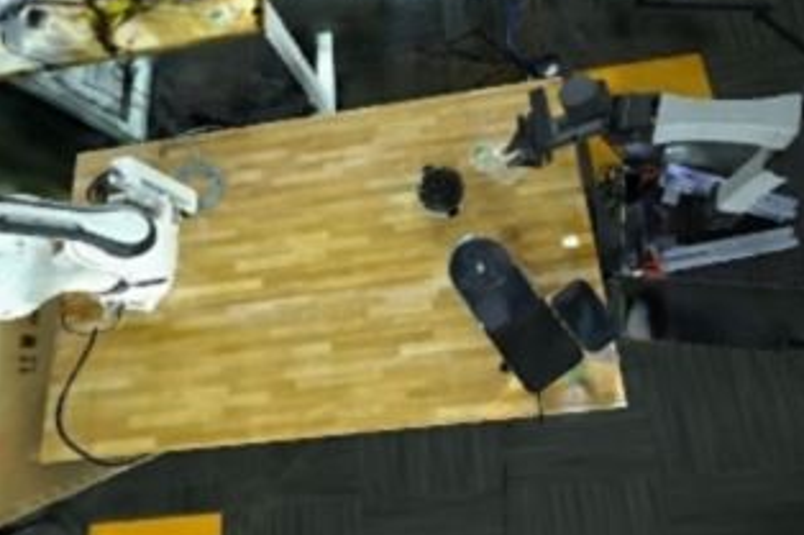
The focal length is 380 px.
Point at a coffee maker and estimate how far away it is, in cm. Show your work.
Position in the image: (492, 293)
Edge pixels: (457, 240), (560, 377)
Apparent size = √((560 - 457)² + (377 - 240)²) = 171 px
Physical size ≈ 30.2 cm
Depth = focal length · physical size / apparent size = 380 · 30.2 / 171 = 67.1 cm
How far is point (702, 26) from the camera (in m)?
1.917
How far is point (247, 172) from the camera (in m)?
1.156
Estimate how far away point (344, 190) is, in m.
1.111
